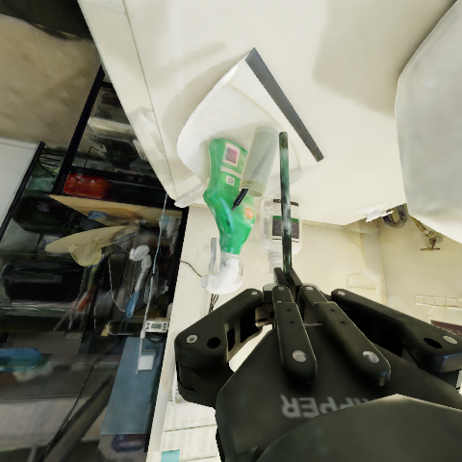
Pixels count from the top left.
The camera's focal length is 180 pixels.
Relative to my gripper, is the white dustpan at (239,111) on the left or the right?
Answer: left
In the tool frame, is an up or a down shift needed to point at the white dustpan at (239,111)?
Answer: up
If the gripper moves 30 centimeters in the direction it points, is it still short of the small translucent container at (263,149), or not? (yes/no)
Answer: no
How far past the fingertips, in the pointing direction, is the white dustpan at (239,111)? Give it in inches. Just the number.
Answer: 5.8
